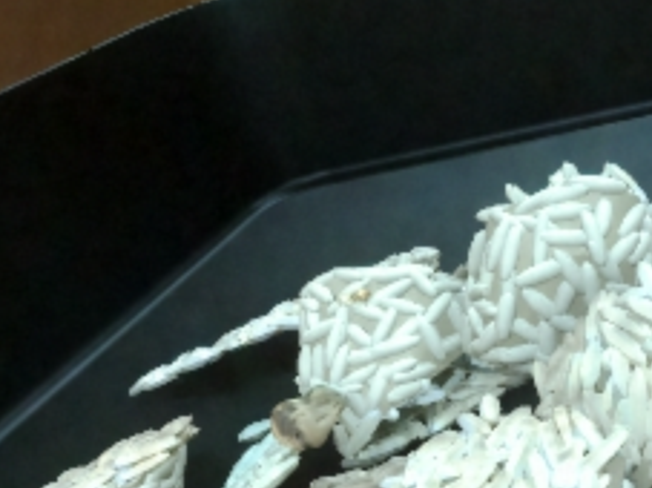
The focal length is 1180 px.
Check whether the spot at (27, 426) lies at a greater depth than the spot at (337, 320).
Yes.
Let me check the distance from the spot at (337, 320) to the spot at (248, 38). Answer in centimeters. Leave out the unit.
13.5
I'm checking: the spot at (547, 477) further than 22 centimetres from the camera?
No.
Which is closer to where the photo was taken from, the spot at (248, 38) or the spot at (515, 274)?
spot at (515, 274)
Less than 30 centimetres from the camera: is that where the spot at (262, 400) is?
Yes.
